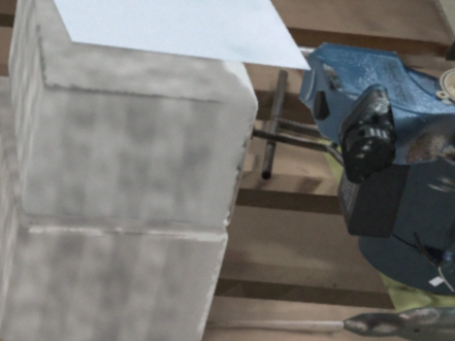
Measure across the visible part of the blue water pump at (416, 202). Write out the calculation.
Actual size: about 19.4 cm
Endpoints: (405, 284), (435, 76)
Size in pixels = sqrt((435 - 405)^2 + (284 - 76)^2) = 210 px
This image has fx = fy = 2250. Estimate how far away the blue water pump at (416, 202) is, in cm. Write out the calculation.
Distance from the camera = focal length * actual size / size in pixels = 2250 * 19.4 / 210 = 207.9 cm
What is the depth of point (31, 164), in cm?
179.2
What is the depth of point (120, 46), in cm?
181.0
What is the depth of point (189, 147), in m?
1.801
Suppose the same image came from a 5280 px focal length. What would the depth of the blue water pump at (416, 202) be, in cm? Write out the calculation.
Distance from the camera = focal length * actual size / size in pixels = 5280 * 19.4 / 210 = 487.8 cm
